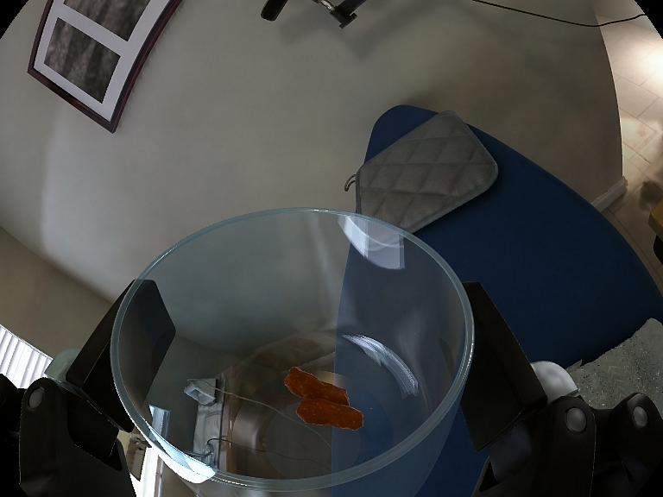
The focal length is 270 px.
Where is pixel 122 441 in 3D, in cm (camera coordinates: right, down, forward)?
(-65.9, 60.8, 51.0)

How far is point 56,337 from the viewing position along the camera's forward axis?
762 mm

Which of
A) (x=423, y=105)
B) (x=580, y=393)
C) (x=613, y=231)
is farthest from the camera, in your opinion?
(x=423, y=105)

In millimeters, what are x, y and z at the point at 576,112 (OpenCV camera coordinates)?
(725, -403, 491)

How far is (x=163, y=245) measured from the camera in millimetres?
824

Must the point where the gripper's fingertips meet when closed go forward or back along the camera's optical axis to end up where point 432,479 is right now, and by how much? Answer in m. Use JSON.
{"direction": "forward", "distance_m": 0.077}

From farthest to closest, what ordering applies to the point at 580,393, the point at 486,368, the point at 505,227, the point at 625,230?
the point at 625,230 → the point at 505,227 → the point at 580,393 → the point at 486,368

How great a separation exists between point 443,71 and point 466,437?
64.7 cm

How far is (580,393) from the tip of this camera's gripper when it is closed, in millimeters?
177

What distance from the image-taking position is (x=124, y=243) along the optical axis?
80.8 cm

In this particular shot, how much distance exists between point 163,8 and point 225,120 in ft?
1.054

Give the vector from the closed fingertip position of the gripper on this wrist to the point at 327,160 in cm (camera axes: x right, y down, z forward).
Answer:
(-0.1, -23.0, 56.5)

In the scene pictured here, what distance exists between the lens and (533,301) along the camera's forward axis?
0.178 m

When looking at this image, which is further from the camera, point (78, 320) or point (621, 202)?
point (78, 320)

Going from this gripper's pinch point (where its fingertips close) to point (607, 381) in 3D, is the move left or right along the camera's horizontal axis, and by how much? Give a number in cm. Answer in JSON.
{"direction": "right", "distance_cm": 17.9}

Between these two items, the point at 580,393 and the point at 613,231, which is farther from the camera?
the point at 613,231

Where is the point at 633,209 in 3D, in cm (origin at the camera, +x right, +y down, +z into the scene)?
(126.2, -16.4, 60.6)

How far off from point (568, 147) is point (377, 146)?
674 millimetres

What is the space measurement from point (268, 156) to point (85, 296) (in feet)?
4.231

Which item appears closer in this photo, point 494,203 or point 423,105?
point 494,203

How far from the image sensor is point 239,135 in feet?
1.906

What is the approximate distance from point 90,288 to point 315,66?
1.480m

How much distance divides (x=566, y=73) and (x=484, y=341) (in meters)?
0.861

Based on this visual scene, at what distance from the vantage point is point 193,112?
1.718 feet

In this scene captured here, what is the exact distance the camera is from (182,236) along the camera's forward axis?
2.627 feet

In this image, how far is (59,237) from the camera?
757 mm

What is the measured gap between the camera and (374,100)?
53.5cm
